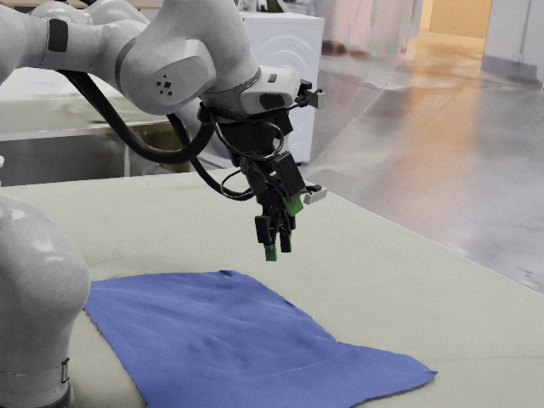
If you stretched a string from point (x=285, y=195) straight to point (x=151, y=93), how long would it be? [centimeters] No need to be exact. Just the number.
25
Roughly how far is point (x=23, y=266) from point (x=161, y=348) in the actual scene? [centimeters] No need to be exact. Just the number.
66
I want to know how far point (x=284, y=175) is from point (x=213, y=374). [centimeters] No need to be exact. Just the number.
55
Between point (x=168, y=314) and point (x=284, y=175), which is nearer the lens?
point (x=284, y=175)
Compare the depth of point (x=213, y=374) and point (x=285, y=195). Which is farther?
point (x=213, y=374)
Does point (x=23, y=266) or point (x=161, y=348) sit farther from the camera?
point (x=161, y=348)
